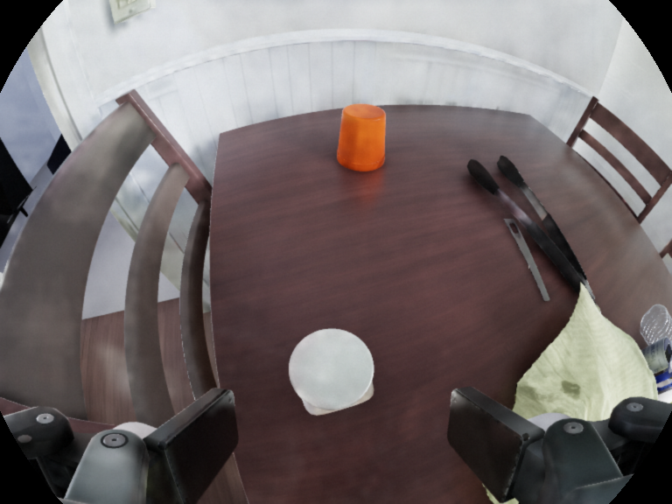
[request] How much farther from the camera is the point at (529,59) than the orange cup @ (367,129)? Answer in inches. Use a full sentence.
[reply] Measured from the camera, the point at (529,59) sits behind the orange cup @ (367,129) by 5.6 inches.
[request] What's the range from the camera to the metal utensil @ (535,275)? Answer in inches. Use a full sentence.
[reply] Judging by eye, the metal utensil @ (535,275) is 10.3 inches from the camera.
[request] how far past the chair @ (66,254) is the dark utensil @ (563,264), depth-wise
Answer in inches. Use a full sentence.
[reply] The dark utensil @ (563,264) is farther from the camera than the chair @ (66,254) by 4.8 inches.
[request] Work out how much farther the point at (553,179) lies from the camera than the point at (161,147) does. Answer in inches. Use a full sentence.
[reply] Along the optical axis, the point at (553,179) is offset behind the point at (161,147) by 3.5 inches.
